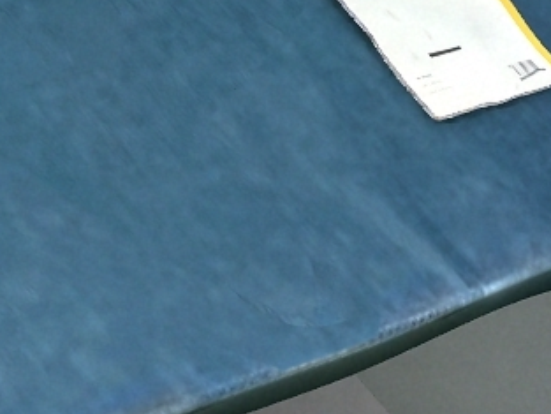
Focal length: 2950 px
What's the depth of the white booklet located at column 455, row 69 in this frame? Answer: Around 5.7 ft
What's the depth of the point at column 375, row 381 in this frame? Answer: Around 9.3 ft
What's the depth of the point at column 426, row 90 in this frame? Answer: Around 5.6 ft
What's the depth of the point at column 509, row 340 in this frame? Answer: Around 9.8 ft
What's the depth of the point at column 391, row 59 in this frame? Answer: Around 5.6 ft
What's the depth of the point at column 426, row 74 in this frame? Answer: Around 5.7 ft
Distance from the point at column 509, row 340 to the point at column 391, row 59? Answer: Around 4.2 ft
